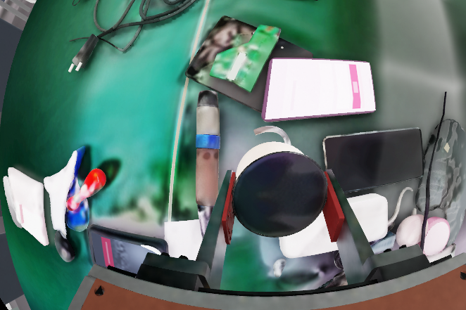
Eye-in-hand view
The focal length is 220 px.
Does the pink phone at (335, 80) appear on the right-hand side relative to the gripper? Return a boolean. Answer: true
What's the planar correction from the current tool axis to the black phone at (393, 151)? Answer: right 6.8in; down 1.9in
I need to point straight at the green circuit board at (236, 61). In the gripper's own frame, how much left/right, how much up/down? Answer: left 1.8in; up 2.5in
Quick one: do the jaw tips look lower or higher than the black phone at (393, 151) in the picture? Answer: lower
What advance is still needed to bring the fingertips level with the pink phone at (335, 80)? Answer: 6.2in
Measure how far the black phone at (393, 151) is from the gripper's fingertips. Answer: 8.6in
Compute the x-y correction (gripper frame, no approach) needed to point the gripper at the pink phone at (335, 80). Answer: right 3.2in; up 1.6in
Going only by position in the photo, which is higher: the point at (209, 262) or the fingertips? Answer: the fingertips
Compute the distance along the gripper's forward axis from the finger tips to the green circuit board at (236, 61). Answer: 6.5in
